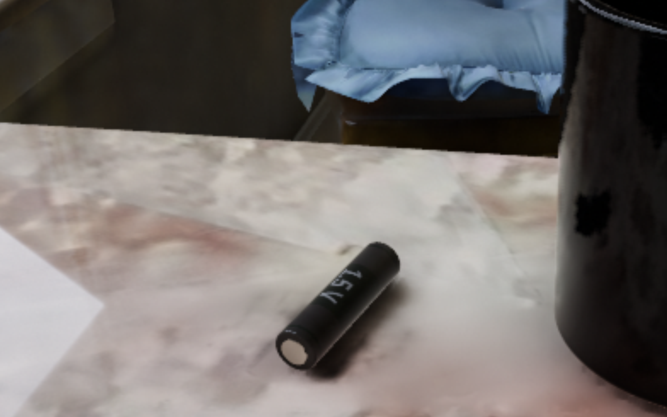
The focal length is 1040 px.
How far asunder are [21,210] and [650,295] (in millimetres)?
221

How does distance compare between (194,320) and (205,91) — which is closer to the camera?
(194,320)

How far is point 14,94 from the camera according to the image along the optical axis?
794 mm

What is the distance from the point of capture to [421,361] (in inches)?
10.76

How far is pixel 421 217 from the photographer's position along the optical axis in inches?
13.37

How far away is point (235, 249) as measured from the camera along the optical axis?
330 mm

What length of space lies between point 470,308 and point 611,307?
0.184 ft

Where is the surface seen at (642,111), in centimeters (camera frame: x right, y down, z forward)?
(6.4, -2.0, 21.5)

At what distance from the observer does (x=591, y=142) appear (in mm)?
232

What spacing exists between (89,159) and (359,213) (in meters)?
0.11

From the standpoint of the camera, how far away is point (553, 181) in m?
0.35

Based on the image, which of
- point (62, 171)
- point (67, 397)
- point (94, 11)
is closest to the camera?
point (67, 397)

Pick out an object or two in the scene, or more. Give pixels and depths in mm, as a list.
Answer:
- light blue chair cushion (417,31): 764 mm
- small battery (312,324): 271 mm

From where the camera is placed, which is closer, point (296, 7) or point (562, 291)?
point (562, 291)

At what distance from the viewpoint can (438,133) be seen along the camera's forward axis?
77.1cm

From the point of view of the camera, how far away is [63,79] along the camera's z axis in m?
0.87

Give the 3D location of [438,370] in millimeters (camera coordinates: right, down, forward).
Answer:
(27, 42, 270)

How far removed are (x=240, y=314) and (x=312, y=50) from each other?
52.2cm
